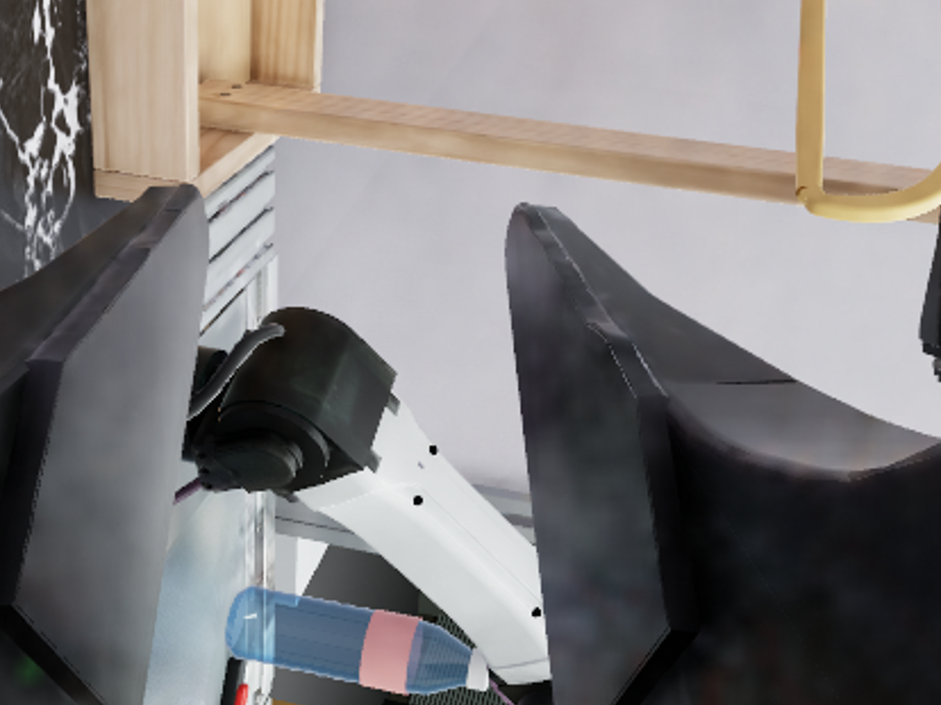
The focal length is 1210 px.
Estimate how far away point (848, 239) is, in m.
0.873
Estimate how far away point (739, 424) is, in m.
0.079
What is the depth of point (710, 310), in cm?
91.9
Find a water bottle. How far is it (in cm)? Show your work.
Location: (360, 647)
Endpoints: (351, 681), (366, 607)
Span in pixels = √((366 − 351)² + (681 − 607)²) = 76 px
Actual span ≈ 5.8 cm
Depth = focal length × actual span ÷ span in pixels = 1210 × 5.8 ÷ 76 = 92.3 cm
